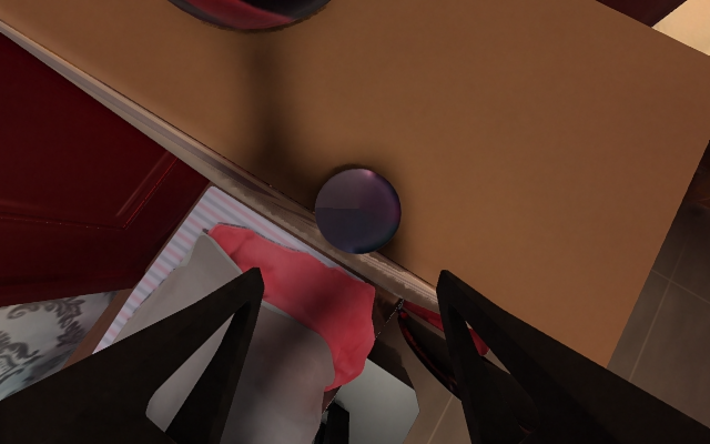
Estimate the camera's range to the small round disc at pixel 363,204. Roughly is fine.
approximately 15 centimeters
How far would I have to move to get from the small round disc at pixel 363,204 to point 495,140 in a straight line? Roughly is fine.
approximately 11 centimeters
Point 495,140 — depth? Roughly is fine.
approximately 17 centimeters
